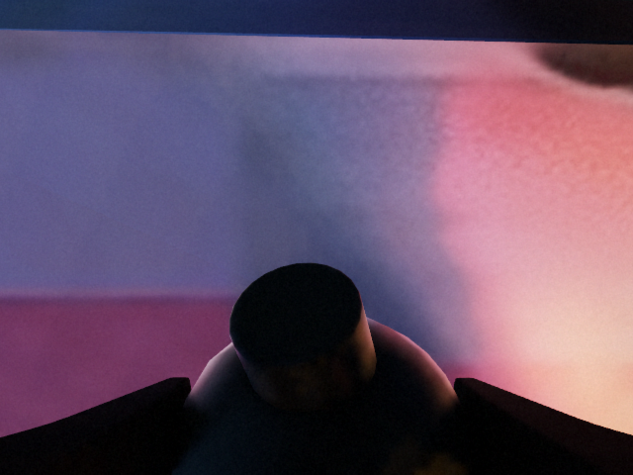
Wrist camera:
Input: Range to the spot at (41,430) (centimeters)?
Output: The camera is 6.9 cm from the spot at (41,430).
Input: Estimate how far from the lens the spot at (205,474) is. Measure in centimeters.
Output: Roughly 8.3 cm from the viewpoint.
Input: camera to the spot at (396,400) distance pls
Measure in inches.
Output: The depth is 3.3 in.
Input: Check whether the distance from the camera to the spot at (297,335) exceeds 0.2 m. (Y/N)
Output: N
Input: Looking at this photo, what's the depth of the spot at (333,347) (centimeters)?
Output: Roughly 7.6 cm.
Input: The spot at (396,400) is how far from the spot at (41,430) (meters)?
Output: That's roughly 0.036 m.
